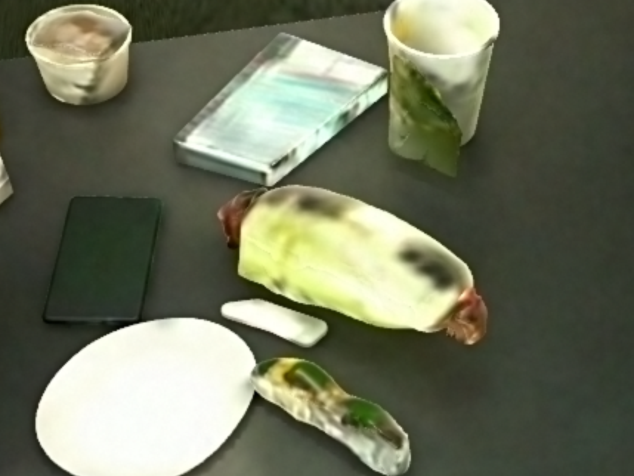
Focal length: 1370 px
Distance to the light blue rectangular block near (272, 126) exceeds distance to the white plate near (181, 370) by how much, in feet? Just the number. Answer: 0.7
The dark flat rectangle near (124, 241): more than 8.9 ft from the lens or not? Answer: No
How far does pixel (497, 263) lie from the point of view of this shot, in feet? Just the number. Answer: 4.7
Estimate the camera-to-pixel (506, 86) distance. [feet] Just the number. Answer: 5.4
